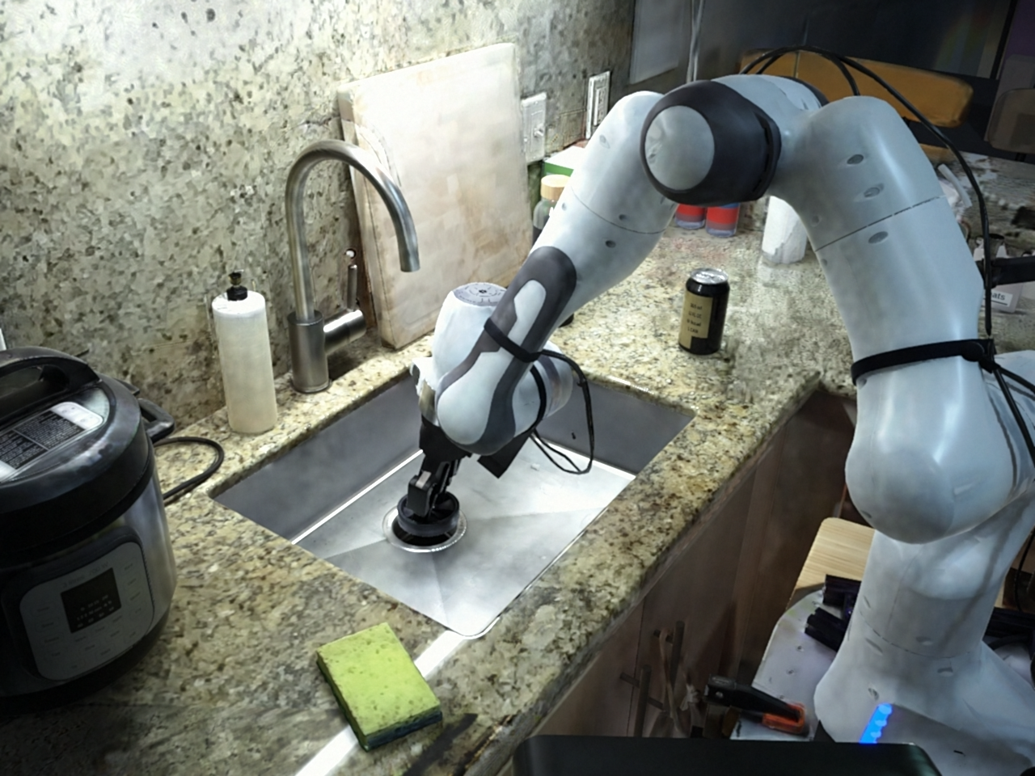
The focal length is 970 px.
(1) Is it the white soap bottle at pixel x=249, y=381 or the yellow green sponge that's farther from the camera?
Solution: the white soap bottle
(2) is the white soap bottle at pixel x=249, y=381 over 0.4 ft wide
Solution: no
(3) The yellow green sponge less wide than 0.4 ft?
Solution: yes
